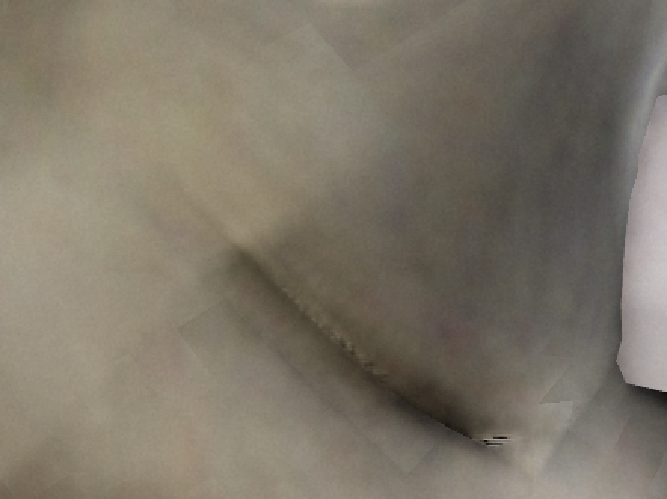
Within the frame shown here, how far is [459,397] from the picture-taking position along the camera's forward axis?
10.2 centimetres

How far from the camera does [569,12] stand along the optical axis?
10.7 centimetres

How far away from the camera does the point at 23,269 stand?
0.359ft

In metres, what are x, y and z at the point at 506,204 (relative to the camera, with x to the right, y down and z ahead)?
(0.014, -0.004, 0.102)

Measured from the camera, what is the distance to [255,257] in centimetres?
10.5

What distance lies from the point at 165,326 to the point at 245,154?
0.017m

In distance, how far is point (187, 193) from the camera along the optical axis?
0.106m

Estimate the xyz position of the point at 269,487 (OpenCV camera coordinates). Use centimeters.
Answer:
(-0.5, 1.9, 10.2)

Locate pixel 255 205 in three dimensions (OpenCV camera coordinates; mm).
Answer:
(-6, -4, 101)

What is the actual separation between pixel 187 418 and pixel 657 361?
0.047m

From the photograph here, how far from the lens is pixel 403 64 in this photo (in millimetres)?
103

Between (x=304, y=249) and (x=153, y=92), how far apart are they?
0.063ft

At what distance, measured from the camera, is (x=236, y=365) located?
10.5cm

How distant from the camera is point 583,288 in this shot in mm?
110

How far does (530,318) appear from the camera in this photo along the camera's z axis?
0.103 meters
